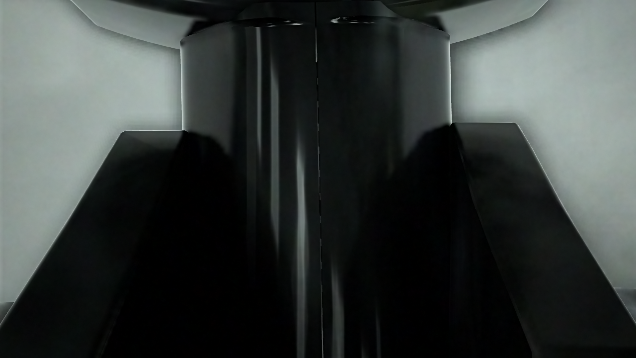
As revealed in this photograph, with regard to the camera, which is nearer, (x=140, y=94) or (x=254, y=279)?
(x=254, y=279)

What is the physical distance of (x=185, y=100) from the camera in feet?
0.232

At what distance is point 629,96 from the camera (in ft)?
0.294

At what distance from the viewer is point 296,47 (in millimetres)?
60

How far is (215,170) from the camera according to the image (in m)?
0.065

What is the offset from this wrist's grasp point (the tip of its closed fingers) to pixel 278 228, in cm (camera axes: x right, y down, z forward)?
(-0.4, 0.0, -1.6)

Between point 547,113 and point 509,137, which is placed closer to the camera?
point 509,137

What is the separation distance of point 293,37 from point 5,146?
50 millimetres

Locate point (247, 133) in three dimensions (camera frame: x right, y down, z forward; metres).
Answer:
(-0.006, -0.004, 0.062)

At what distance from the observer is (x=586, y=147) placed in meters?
0.090

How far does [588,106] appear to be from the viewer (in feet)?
0.294

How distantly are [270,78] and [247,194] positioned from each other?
1.1cm

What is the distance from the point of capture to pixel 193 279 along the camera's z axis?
0.069 m

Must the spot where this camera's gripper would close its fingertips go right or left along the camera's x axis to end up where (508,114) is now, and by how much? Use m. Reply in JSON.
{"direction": "right", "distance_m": 0.025}

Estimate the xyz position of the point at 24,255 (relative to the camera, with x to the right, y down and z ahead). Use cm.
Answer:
(-3.9, 1.0, 9.0)

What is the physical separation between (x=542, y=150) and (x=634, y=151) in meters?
0.012

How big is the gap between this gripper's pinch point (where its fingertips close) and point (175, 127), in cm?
2.5

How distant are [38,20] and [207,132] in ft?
0.124

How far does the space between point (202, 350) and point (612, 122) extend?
60mm

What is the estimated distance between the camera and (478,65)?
3.52 inches

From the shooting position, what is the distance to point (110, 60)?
0.089 metres

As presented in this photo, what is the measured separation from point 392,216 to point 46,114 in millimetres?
52

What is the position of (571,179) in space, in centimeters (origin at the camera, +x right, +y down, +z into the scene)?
(3.4, 0.0, 9.0)
